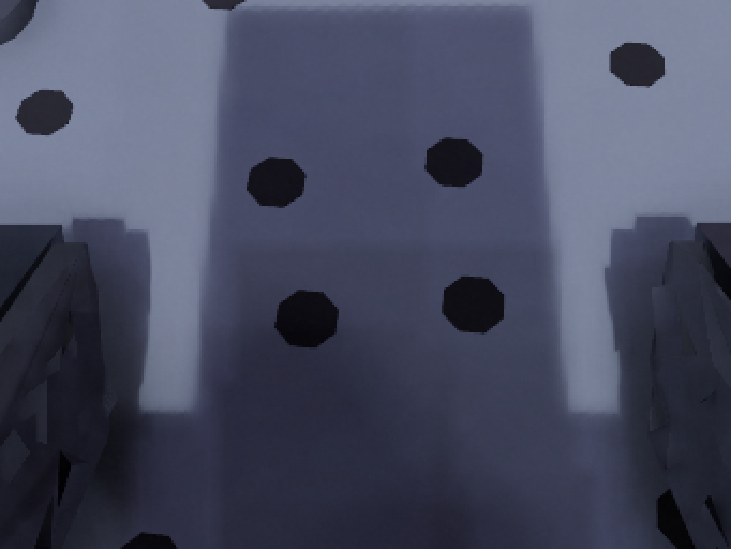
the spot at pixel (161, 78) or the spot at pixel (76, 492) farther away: the spot at pixel (161, 78)
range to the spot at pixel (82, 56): 0.09 metres
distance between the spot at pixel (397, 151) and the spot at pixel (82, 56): 0.03 metres
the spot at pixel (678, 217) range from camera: 0.09 metres
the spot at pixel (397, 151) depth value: 0.09 metres
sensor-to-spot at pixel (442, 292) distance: 0.08 metres
